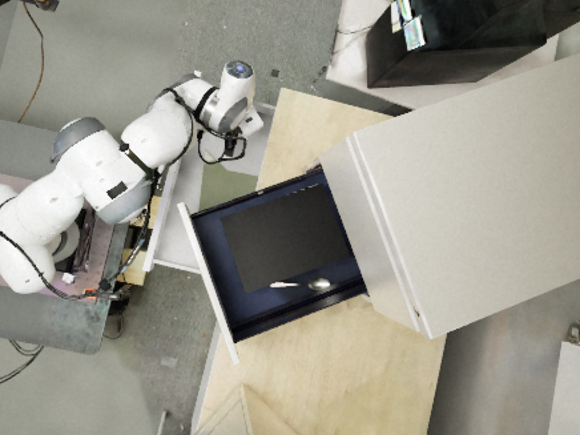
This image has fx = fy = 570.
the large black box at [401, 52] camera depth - 1.52 metres
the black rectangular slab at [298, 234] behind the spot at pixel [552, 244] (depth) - 0.48 metres
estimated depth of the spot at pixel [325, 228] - 1.52 metres
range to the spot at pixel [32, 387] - 2.38 metres
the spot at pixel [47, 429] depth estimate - 2.39 metres
